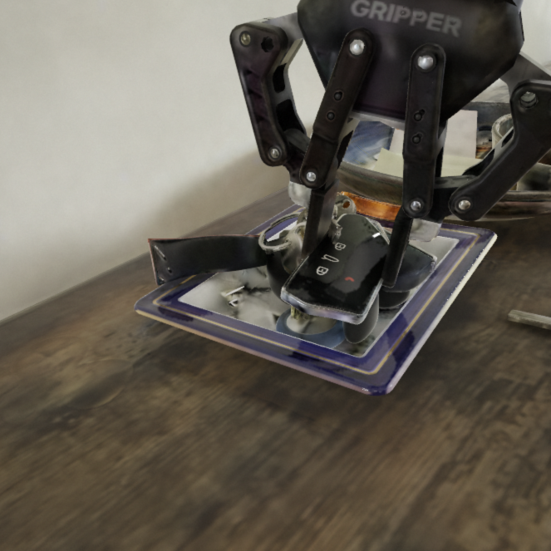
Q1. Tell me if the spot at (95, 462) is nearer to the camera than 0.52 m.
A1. yes

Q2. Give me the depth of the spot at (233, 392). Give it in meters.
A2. 0.239 m

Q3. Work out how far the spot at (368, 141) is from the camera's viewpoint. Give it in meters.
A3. 0.522 m

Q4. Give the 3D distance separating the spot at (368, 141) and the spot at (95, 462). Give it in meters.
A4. 0.412 m

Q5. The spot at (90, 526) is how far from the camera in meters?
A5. 0.184 m

